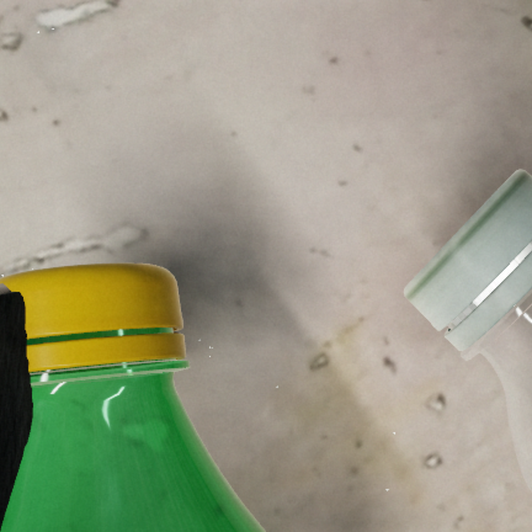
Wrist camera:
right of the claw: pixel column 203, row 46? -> No
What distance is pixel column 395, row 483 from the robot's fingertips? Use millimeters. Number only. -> 107
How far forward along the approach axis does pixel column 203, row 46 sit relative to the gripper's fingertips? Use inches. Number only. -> 4.8
